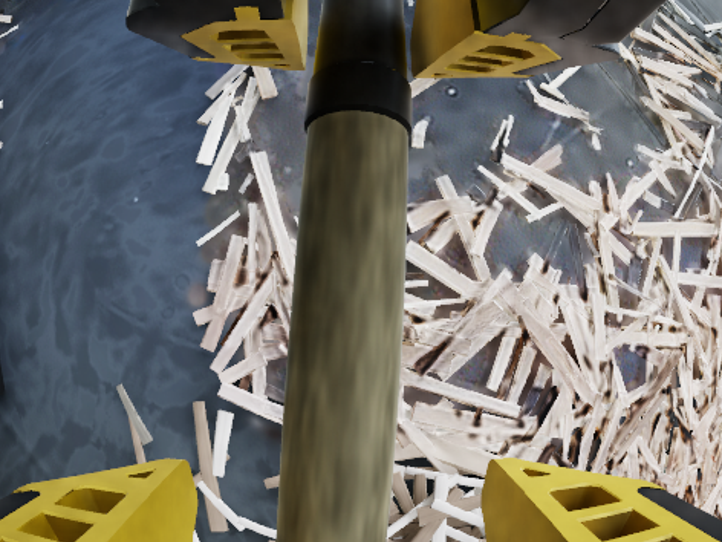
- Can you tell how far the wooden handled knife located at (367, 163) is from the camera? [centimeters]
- Close to 10 centimeters.
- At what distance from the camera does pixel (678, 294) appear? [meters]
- It's about 0.26 meters away.
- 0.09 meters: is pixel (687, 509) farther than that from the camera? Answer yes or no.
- No
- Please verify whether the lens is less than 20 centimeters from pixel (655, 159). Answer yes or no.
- No
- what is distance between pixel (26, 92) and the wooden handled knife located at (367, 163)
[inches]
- approx 13 inches
